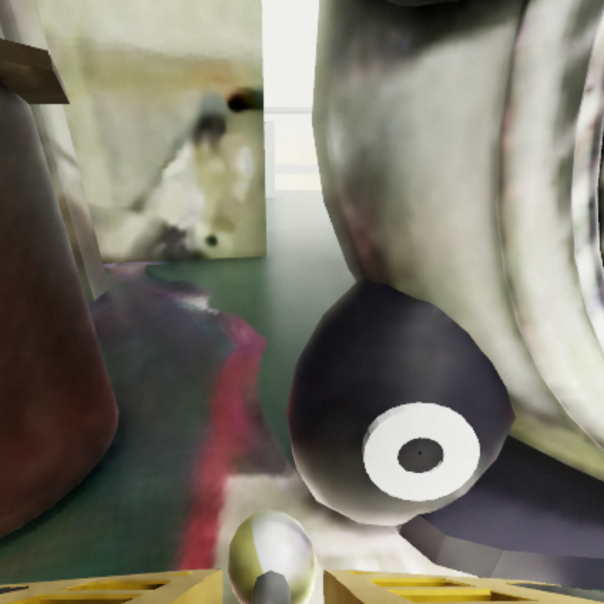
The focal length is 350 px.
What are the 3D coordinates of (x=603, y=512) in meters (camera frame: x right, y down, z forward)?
(0.079, 0.056, 0.091)

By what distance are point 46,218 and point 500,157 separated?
0.103m

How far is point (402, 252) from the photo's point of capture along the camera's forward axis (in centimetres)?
7.9

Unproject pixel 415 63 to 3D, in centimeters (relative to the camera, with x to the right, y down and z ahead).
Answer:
(1.9, -4.1, 6.9)

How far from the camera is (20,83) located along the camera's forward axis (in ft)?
0.319

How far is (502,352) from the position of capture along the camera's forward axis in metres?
0.075

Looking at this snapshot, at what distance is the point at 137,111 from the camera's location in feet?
0.986

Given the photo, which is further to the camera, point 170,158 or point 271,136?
point 271,136

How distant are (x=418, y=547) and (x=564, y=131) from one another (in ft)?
0.322

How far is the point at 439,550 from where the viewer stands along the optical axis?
0.085 meters

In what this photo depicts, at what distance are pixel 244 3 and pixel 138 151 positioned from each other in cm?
13.6

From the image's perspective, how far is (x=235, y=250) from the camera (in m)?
0.358

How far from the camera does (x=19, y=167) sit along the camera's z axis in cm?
8.1

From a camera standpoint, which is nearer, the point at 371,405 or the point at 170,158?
the point at 371,405

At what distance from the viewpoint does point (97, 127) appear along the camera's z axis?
29.7cm

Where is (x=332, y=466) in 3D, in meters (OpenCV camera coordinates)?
(0.008, 0.042, 0.084)

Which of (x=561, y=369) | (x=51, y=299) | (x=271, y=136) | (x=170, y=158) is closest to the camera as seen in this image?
(x=561, y=369)

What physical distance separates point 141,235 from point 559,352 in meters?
0.341

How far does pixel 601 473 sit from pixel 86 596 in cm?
10.9

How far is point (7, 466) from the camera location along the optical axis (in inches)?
3.13

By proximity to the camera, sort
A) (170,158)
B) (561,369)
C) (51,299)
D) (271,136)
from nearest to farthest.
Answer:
(561,369) < (51,299) < (170,158) < (271,136)

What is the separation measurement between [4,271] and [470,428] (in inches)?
4.27
